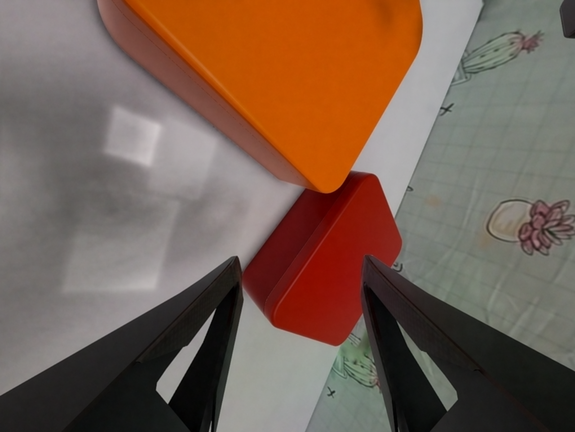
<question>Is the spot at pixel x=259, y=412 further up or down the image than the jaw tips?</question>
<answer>down</answer>
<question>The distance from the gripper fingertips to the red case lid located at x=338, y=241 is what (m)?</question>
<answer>0.116 m</answer>
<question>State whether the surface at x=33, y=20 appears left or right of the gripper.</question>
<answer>left</answer>
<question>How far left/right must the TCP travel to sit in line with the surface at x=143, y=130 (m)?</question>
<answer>left 0.106 m</answer>
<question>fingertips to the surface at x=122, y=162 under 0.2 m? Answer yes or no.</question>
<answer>yes</answer>
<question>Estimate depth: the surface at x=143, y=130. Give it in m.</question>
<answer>0.139 m</answer>
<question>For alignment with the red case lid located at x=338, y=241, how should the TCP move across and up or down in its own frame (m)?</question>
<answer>right 0.043 m / down 0.055 m</answer>
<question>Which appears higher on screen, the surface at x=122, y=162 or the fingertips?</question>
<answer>the surface at x=122, y=162</answer>
